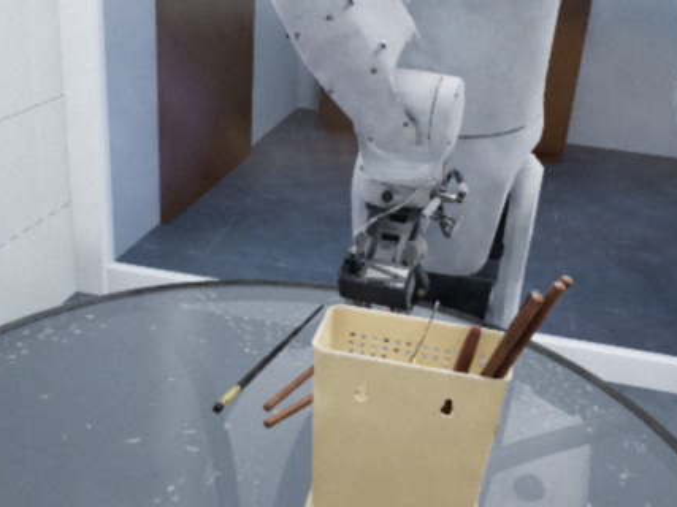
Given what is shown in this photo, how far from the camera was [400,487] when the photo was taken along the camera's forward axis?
0.648 metres

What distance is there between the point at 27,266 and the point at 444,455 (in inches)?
72.85

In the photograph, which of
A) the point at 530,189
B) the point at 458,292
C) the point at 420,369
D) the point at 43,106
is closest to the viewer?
the point at 420,369

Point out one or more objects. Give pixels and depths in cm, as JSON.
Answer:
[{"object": "brown wooden chopstick", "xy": [278, 396], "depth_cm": 81.0}, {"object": "black chopstick", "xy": [225, 403], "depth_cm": 79.6}]

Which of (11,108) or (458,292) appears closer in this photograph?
(458,292)

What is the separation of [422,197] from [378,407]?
284 mm

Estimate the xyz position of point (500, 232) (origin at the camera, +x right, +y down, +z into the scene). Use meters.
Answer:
(0.209, -0.028, 1.085)

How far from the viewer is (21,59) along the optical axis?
6.774 ft

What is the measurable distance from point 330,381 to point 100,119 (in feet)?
6.108

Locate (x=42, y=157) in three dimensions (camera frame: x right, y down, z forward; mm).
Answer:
(-773, -250, 2223)

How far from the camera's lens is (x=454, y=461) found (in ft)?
2.054

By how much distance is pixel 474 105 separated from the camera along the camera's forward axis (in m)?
0.968

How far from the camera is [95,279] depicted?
248.3 cm

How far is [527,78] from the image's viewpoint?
976mm

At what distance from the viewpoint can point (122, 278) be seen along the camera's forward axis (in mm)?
2480

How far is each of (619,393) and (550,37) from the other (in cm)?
42.0

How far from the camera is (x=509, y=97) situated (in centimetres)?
97.5

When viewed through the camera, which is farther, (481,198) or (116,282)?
(116,282)
